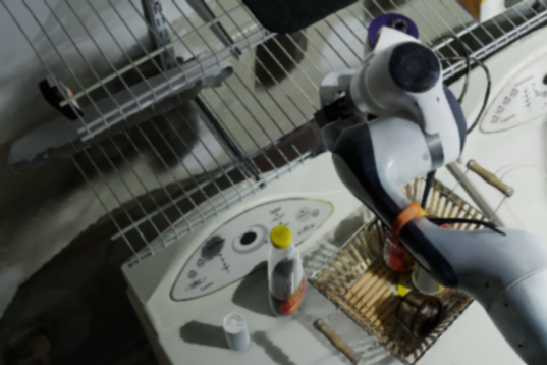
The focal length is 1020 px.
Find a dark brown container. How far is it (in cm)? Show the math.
Position in the image: (409, 311)
Edge pixels: (404, 327), (434, 296)
Size in pixels = √((434 - 404)² + (327 - 296)²) = 43 px
Physical size ≈ 7.9 cm
Depth = focal length × physical size / size in pixels = 1020 × 7.9 / 43 = 187.4 cm
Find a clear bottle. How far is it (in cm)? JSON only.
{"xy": [282, 289], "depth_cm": 185.5}
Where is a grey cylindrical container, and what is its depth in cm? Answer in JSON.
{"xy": [239, 342], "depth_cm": 188.5}
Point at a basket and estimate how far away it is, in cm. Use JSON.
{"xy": [454, 304], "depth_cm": 194.8}
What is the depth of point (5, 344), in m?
2.300
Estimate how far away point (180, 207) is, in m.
2.309
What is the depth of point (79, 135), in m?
1.761
